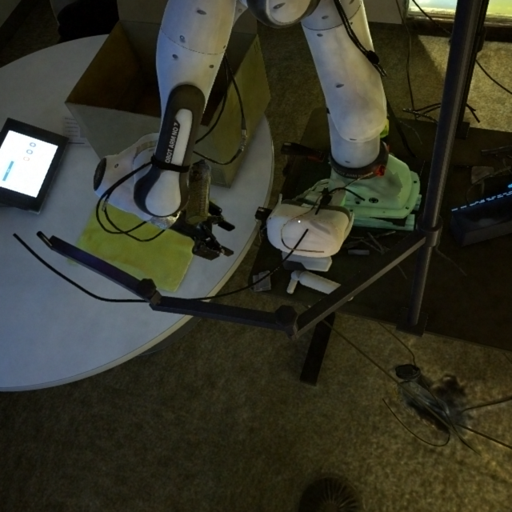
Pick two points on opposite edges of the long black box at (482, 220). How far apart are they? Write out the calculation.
Real span ≈ 8.5 cm
Edges: (478, 204), (488, 239)
Span in the image = √((488 - 478)² + (239 - 204)²) = 36 px
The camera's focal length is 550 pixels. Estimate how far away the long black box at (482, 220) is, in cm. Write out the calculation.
Depth = focal length × real span / span in the image = 550 × 8.5 / 36 = 129.9 cm
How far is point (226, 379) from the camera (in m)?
2.070
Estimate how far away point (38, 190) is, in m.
1.707
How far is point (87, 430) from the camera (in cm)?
206.5
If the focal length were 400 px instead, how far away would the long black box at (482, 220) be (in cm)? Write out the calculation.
Depth = focal length × real span / span in the image = 400 × 8.5 / 36 = 94.4 cm
